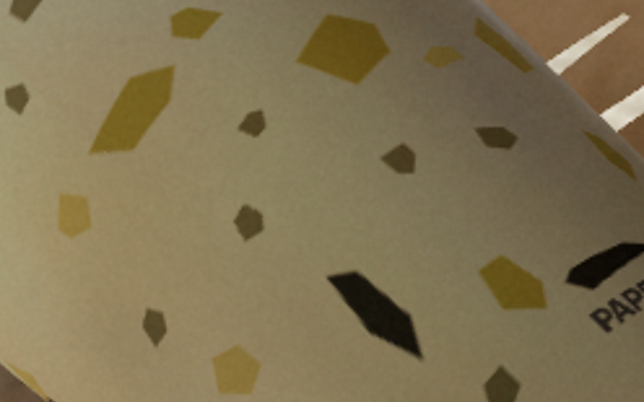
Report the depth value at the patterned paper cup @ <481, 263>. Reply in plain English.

It's 24.7 centimeters away.

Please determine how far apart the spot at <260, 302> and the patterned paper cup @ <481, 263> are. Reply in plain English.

Approximately 2.4 centimeters.

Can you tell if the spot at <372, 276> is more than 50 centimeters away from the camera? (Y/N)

N

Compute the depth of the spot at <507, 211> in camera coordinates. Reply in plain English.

Looks like 25.1 centimeters.

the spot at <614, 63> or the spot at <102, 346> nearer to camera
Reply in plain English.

The spot at <102, 346> sits closer.

